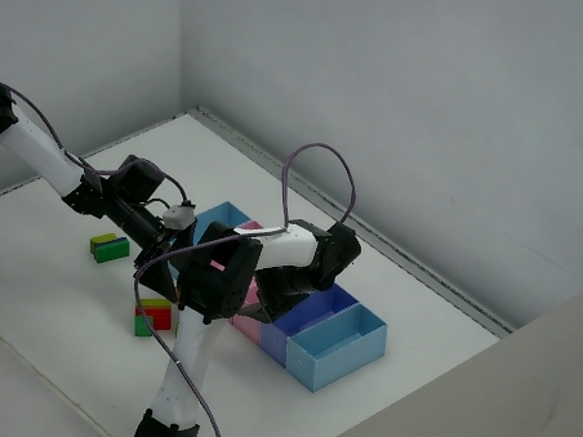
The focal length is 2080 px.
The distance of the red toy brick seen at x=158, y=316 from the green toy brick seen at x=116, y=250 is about 0.2 m.
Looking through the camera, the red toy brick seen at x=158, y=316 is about 3.7 m away.
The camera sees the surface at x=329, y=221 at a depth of 4.0 m.
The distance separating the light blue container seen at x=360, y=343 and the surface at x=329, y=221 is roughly 0.4 m.
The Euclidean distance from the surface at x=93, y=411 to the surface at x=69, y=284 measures 0.3 m.
